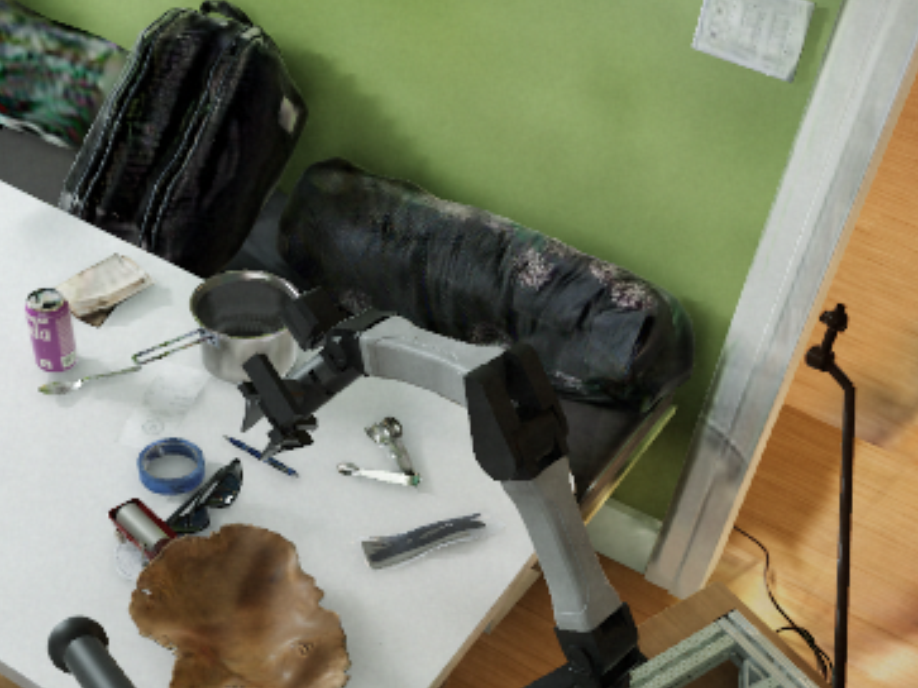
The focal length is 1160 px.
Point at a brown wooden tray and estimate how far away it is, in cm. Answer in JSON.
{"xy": [228, 661], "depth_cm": 144.5}
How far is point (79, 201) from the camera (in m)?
2.188
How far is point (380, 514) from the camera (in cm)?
165.4
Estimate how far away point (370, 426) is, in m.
1.778
